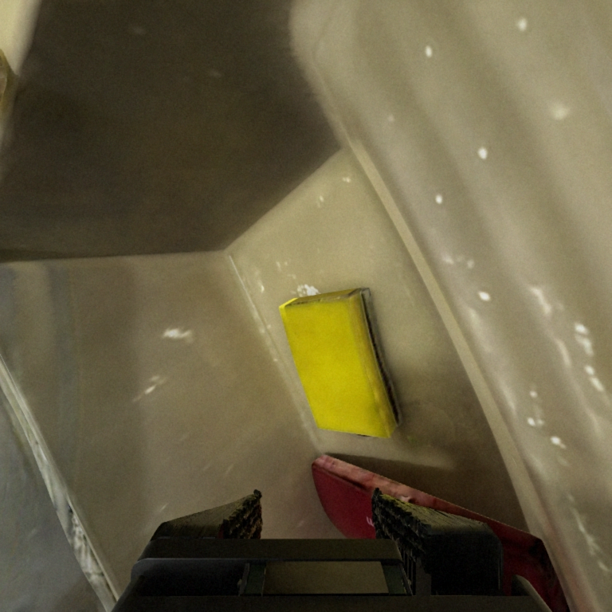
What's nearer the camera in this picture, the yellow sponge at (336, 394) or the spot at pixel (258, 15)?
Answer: The spot at pixel (258, 15).
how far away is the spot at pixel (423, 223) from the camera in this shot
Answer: Approx. 14.3 cm.
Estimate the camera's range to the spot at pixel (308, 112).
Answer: Approx. 21.5 cm.
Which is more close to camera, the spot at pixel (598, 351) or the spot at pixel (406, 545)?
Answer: The spot at pixel (598, 351).
